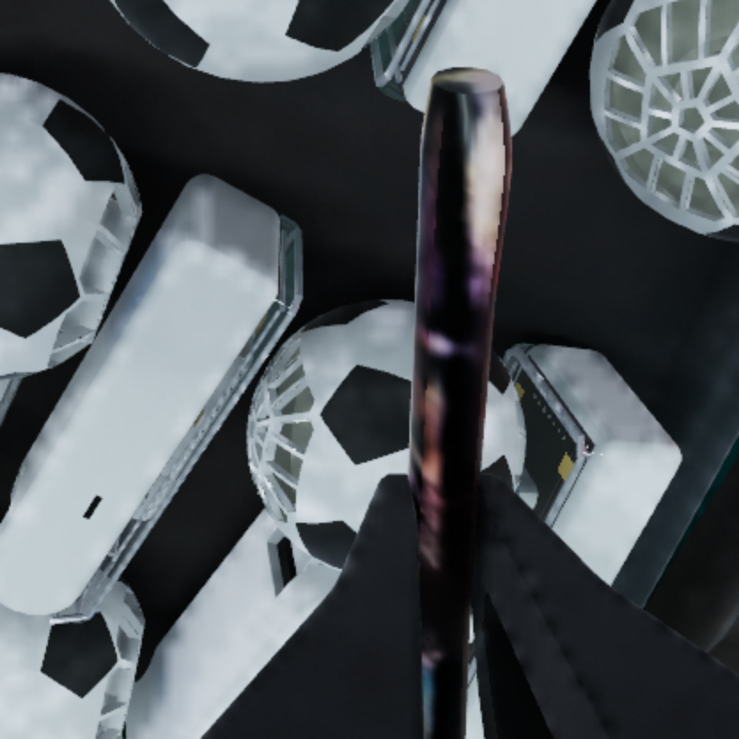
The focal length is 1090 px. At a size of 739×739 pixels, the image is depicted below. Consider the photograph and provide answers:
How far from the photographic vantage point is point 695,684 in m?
0.084

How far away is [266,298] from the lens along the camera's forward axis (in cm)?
22.3

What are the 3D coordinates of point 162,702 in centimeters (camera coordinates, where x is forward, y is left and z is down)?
(31.2, 5.9, 9.4)

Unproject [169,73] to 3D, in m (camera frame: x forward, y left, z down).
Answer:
(0.238, 0.045, -0.066)

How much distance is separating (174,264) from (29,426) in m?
0.097

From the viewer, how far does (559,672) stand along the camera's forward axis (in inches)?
3.58

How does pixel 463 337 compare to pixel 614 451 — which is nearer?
pixel 463 337

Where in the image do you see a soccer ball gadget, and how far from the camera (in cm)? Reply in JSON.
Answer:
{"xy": [15, 185], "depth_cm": 19.8}

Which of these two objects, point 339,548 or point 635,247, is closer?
point 339,548

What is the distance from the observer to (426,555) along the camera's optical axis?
133 mm

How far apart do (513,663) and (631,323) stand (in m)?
0.167

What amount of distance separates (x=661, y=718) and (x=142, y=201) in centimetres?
20.2

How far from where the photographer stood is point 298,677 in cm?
8.4

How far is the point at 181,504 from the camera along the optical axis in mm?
308

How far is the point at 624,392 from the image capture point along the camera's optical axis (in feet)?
0.865

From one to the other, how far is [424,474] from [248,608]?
0.558 ft

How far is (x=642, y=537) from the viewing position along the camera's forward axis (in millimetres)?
303

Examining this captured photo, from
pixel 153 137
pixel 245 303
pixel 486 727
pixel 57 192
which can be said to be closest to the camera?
pixel 486 727
